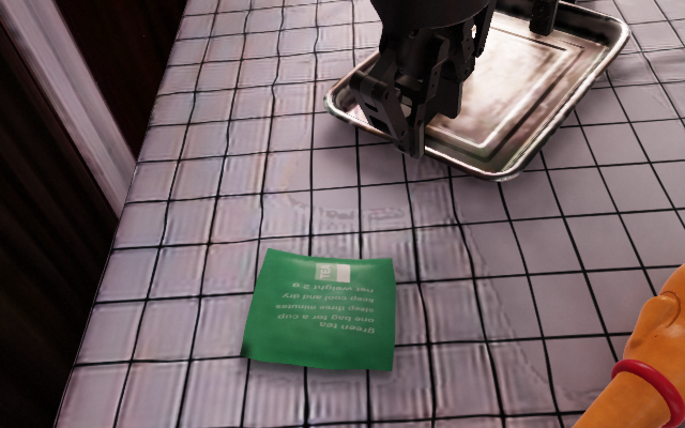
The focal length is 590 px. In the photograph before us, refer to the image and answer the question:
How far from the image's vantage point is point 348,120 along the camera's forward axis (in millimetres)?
494

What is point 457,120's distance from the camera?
508 mm

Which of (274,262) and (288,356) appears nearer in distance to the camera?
(288,356)

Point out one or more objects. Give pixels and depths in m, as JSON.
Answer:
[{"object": "green packet", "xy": [317, 314], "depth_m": 0.391}]

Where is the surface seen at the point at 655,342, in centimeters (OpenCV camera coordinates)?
(16.6, 6.9, 31.3)

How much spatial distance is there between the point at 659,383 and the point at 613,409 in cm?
2.7

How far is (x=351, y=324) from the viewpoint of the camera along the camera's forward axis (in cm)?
38.4

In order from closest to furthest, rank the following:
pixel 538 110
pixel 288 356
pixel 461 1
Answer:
pixel 461 1 → pixel 288 356 → pixel 538 110

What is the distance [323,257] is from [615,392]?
0.673 feet

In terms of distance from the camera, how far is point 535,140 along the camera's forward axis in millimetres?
456

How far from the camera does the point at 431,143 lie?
1.617 feet

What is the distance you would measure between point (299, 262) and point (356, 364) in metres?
0.090

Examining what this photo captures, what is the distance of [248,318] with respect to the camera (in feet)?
1.299

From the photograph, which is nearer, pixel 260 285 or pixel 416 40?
pixel 416 40

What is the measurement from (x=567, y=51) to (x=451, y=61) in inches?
7.61

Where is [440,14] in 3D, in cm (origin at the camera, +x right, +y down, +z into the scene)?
(5.3, -10.8, 31.9)

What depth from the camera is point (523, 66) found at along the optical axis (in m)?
0.547

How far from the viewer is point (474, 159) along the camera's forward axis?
47.6cm
